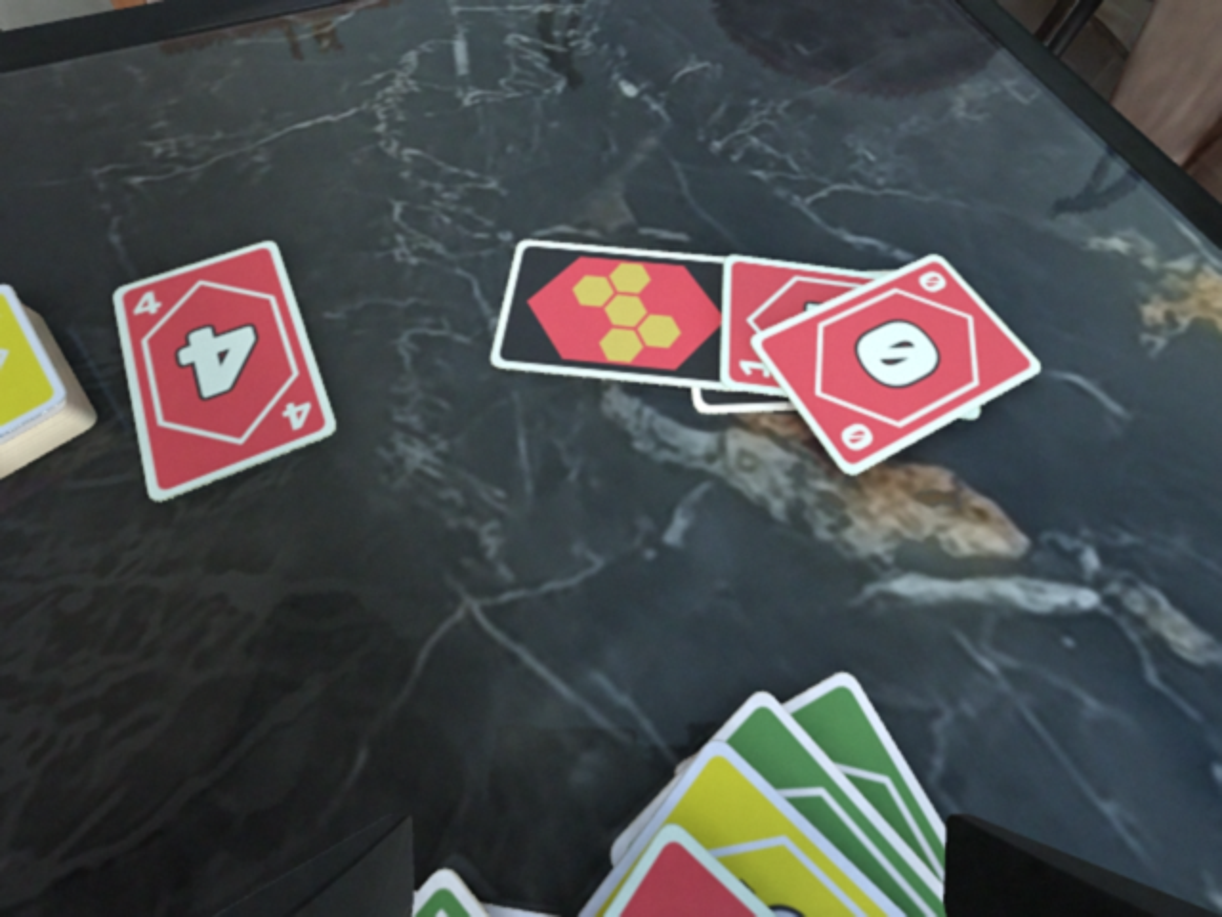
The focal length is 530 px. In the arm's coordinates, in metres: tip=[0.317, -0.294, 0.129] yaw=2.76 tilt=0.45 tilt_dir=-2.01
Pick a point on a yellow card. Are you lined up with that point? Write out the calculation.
Yellow card: pixel (749, 835)
Going straight down, the gripper lands at: (639, 773)
Offset right in the picture ~ 0.025 m
Offset up in the picture ~ -0.012 m
Picture right, in the arm's axes = (cos(yaw), sin(yaw)) = (cos(2.76), sin(2.76)) = (-0.928, 0.372)
Picture up, in the arm's axes = (-sin(yaw), cos(yaw)) = (-0.372, -0.928)
Move = offset right * picture right + offset up * picture up = 0.025 * (-0.928, 0.372) + (-0.012) * (-0.372, -0.928) = (-0.019, 0.020) m
Goal = tip + move = (0.317, -0.294) + (-0.019, 0.020) = (0.298, -0.274) m
Length of the move = sqrt((-0.019)**2 + 0.020**2) = 0.028 m
Lined up (within 0.02 m)? 0.028 >= 0.02, so no
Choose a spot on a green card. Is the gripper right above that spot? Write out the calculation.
Green card: pixel (835, 715)
Going straight down, the gripper lands at: (639, 773)
Offset right in the picture ~ 0.052 m
Offset up in the picture ~ 0.013 m
Picture right, in the arm's axes = (cos(yaw), sin(yaw)) = (cos(2.76), sin(2.76)) = (-0.928, 0.372)
Picture up, in the arm's axes = (-sin(yaw), cos(yaw)) = (-0.372, -0.928)
Move = offset right * picture right + offset up * picture up = 0.052 * (-0.928, 0.372) + 0.013 * (-0.372, -0.928) = (-0.053, 0.007) m
Goal = tip + move = (0.317, -0.294) + (-0.053, 0.007) = (0.264, -0.287) m
Length of the move = sqrt((-0.053)**2 + 0.007**2) = 0.053 m
Lined up (within 0.02 m)? 0.053 >= 0.02, so no
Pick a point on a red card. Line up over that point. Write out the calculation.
Red card: pixel (212, 335)
Going straight down, the gripper lands at: (639, 773)
Offset right in the picture ~ -0.141 m
Offset up in the picture ~ 0.129 m
Picture right, in the arm's axes = (cos(yaw), sin(yaw)) = (cos(2.76), sin(2.76)) = (-0.928, 0.372)
Picture up, in the arm's axes = (-sin(yaw), cos(yaw)) = (-0.372, -0.928)
Move = offset right * picture right + offset up * picture up = -0.141 * (-0.928, 0.372) + 0.129 * (-0.372, -0.928) = (0.083, -0.172) m
Goal = tip + move = (0.317, -0.294) + (0.083, -0.172) = (0.400, -0.466) m
Length of the move = sqrt(0.083**2 + (-0.172)**2) = 0.191 m
Lined up to begin with (within 0.02 m)? 0.191 >= 0.02, so no
